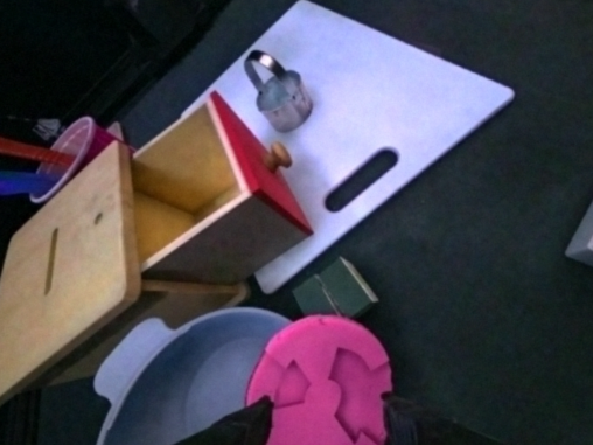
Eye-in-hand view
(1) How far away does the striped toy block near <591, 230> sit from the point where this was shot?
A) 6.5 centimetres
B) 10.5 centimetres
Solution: B
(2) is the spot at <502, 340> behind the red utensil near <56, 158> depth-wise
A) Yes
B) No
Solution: B
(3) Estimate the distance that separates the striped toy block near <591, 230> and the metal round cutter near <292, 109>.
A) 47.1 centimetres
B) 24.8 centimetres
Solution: B
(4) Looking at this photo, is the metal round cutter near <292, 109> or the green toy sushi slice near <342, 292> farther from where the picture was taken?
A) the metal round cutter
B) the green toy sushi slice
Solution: A
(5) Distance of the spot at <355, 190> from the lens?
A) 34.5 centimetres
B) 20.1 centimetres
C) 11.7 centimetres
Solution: B
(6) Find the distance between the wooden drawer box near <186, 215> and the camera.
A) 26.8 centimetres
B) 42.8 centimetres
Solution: A
